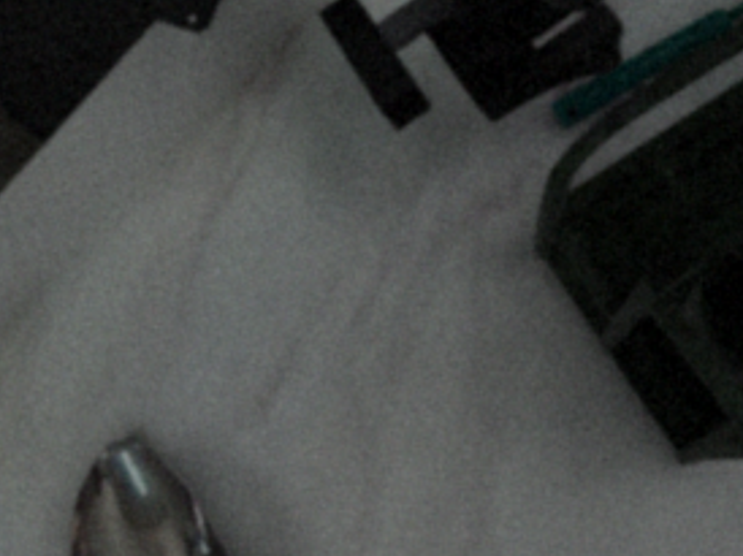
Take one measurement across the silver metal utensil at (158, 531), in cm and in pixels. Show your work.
True size ≈ 9.8 cm
Opposite edges: (71, 531), (216, 531)
Size in pixels = 216 - 71 = 145 px
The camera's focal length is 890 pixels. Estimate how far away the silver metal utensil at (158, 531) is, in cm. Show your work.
Depth = focal length * true size / size in pixels = 890 * 9.8 / 145 = 60.2 cm
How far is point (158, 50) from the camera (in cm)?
69.3
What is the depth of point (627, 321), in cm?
49.0
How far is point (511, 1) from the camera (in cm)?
51.3
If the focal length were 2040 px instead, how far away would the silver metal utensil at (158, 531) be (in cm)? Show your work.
Depth = focal length * true size / size in pixels = 2040 * 9.8 / 145 = 137.9 cm
